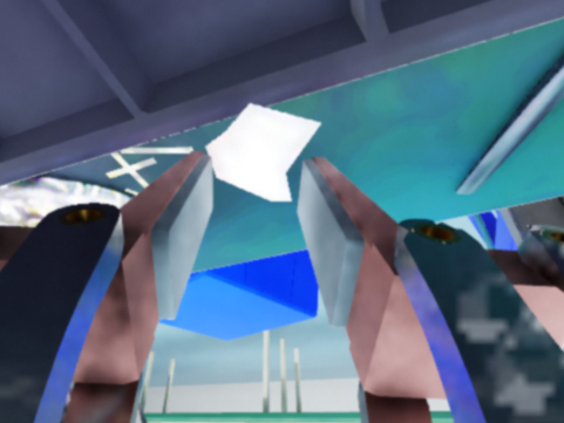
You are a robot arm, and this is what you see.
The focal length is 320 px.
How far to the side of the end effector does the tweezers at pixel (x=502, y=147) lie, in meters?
0.132 m right
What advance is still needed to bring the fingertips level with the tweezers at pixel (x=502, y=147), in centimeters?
7.1 cm
